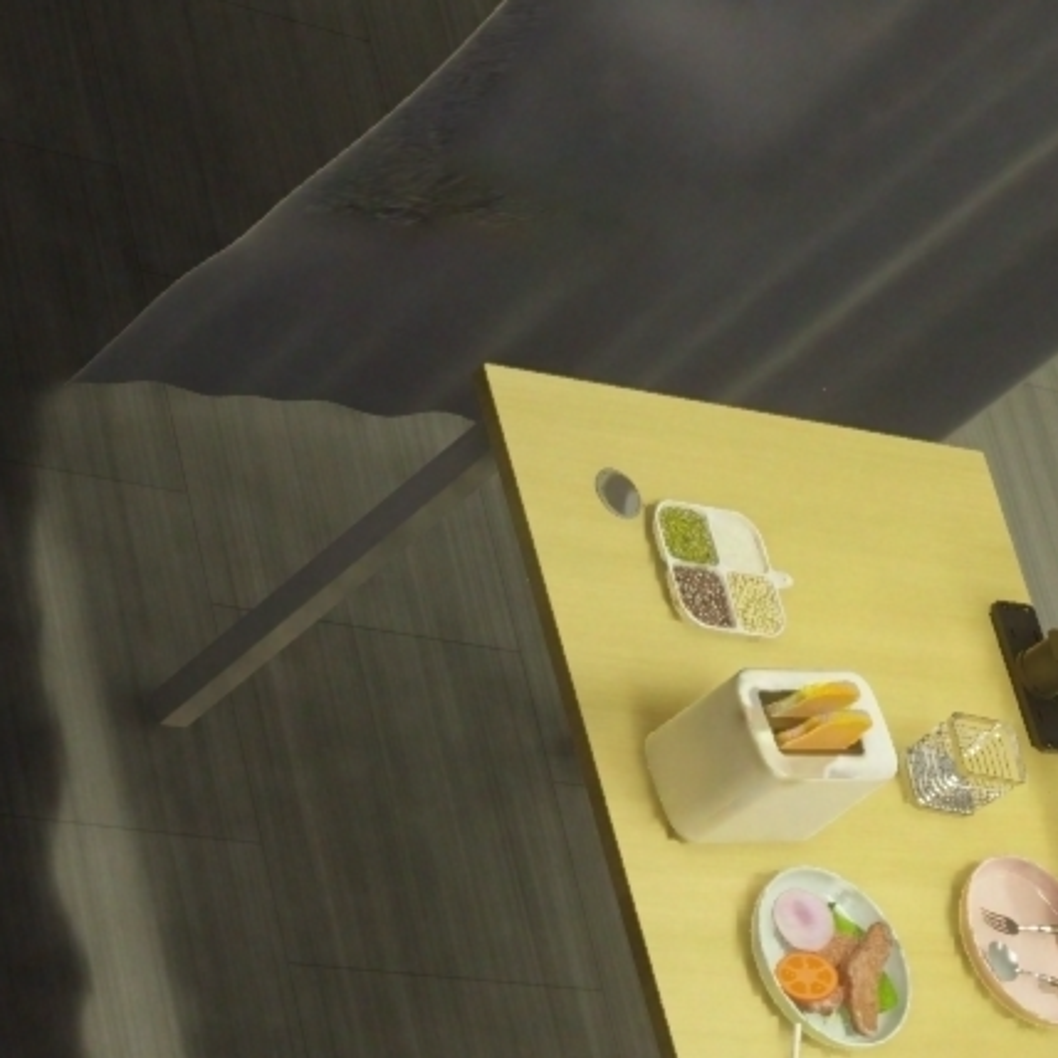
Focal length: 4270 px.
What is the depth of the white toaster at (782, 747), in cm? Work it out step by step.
Actual span: about 26.4 cm
Opposite edges: (672, 826), (867, 687)
Apparent span = sqrt((867 - 672)^2 + (826 - 687)^2) = 239 px
Depth = focal length * actual span / apparent span = 4270 * 26.4 / 239 = 471.7 cm
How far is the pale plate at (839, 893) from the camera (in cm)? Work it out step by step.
Actual span: about 21.5 cm
Opposite edges: (761, 890), (899, 1027)
Apparent span = sqrt((899 - 761)^2 + (1027 - 890)^2) = 194 px
Depth = focal length * actual span / apparent span = 4270 * 21.5 / 194 = 473.2 cm
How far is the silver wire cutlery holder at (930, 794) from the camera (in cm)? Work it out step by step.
Actual span: about 14.8 cm
Opposite edges: (907, 798), (1015, 731)
Apparent span = sqrt((1015 - 907)^2 + (798 - 731)^2) = 127 px
Depth = focal length * actual span / apparent span = 4270 * 14.8 / 127 = 497.6 cm
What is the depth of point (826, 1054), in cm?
450.5
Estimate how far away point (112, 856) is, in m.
4.941
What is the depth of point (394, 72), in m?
5.976
